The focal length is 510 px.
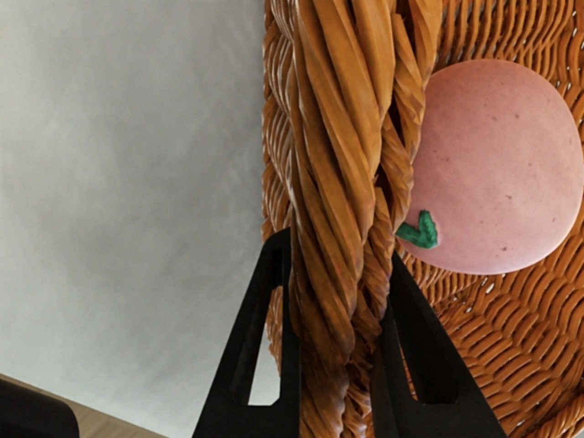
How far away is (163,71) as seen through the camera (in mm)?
160

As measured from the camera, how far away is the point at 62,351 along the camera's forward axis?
0.637 ft

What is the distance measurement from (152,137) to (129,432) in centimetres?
143.3

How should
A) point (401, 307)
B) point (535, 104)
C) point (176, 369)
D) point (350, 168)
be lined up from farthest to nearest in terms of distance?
point (176, 369)
point (535, 104)
point (401, 307)
point (350, 168)

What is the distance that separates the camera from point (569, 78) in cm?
20.5

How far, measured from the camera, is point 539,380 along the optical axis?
246mm

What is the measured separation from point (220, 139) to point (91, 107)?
46 millimetres

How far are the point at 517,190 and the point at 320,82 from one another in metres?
0.097

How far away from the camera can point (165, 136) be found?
17.2 centimetres

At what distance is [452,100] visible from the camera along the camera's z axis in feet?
0.454

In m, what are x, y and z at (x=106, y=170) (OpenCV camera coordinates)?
(-0.061, -0.016, 0.167)

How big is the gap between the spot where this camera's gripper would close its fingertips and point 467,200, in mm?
42

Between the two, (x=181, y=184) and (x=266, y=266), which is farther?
(x=181, y=184)

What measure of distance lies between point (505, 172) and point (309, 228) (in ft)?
0.271

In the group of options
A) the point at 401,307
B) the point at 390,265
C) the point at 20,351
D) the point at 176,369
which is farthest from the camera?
the point at 176,369

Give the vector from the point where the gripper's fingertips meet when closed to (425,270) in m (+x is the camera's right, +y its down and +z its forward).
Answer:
(0.052, 0.016, 0.104)

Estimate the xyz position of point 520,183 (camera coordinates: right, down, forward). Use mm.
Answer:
(61, -9, 136)

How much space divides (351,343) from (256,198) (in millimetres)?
127

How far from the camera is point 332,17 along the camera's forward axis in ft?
0.175

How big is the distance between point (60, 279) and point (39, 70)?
0.242 feet

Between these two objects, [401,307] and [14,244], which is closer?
[401,307]

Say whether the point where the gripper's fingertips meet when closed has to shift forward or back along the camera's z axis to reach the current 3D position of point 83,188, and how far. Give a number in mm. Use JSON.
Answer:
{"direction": "forward", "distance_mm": 39}

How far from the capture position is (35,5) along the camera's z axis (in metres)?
0.133

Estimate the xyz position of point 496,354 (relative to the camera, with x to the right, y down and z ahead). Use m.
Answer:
(0.101, 0.067, 0.251)

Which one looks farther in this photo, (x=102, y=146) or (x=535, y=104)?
(x=102, y=146)

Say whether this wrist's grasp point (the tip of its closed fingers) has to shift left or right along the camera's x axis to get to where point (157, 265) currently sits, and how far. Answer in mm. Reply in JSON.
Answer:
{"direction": "left", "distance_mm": 61}

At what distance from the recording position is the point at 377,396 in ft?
0.302
